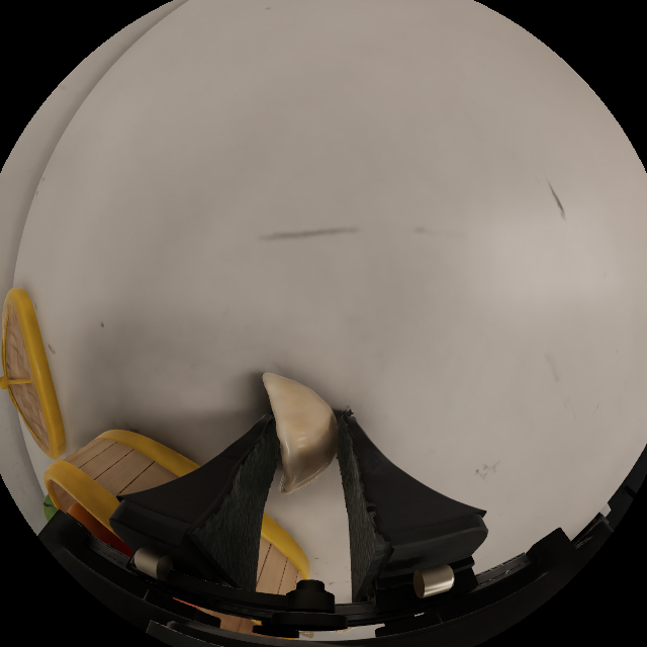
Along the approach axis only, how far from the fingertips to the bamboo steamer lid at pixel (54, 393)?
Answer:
It's 0.024 m.
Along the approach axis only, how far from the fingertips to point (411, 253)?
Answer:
It's 0.008 m.
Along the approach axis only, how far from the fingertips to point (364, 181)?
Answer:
It's 0.013 m.
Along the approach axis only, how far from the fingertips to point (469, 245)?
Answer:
It's 0.006 m.
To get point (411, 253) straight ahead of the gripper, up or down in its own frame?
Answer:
Go up.
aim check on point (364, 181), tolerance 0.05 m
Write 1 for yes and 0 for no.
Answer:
0
